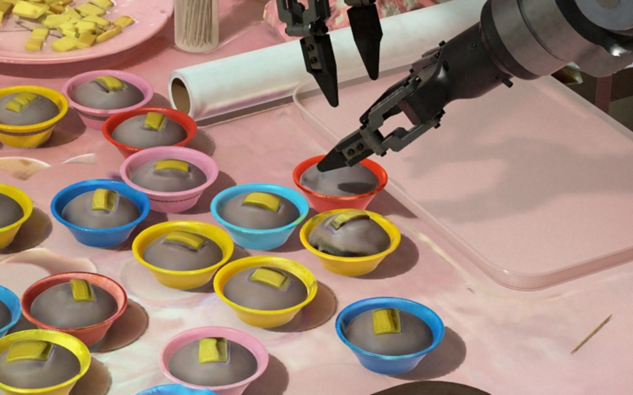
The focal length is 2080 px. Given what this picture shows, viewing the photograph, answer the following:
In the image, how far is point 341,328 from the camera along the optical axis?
1.485m

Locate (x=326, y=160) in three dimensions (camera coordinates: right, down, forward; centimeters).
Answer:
(0.8, -2.8, 160.4)

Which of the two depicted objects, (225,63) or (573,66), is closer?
(225,63)

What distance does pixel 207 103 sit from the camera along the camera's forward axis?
5.807 ft

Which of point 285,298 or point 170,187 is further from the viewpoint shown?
point 170,187

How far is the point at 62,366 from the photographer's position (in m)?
1.430

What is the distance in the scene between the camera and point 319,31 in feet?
5.158

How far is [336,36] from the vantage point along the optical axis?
72.40 inches

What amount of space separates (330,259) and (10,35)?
1.612 feet

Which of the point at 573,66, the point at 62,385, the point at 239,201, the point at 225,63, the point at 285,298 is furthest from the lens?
the point at 573,66

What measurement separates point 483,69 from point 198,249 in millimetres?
252

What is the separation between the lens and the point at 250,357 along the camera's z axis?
1.451 metres

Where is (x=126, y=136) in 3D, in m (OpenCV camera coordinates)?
(-0.157, -0.051, 1.714)

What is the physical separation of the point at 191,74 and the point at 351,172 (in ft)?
0.649

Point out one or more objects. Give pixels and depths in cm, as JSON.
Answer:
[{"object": "pink container", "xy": [145, 88], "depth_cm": 179.1}, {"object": "red container", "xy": [54, 302], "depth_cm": 149.0}]

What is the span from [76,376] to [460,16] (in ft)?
2.056

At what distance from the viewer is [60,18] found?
6.325 feet

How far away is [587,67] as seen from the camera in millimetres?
1508
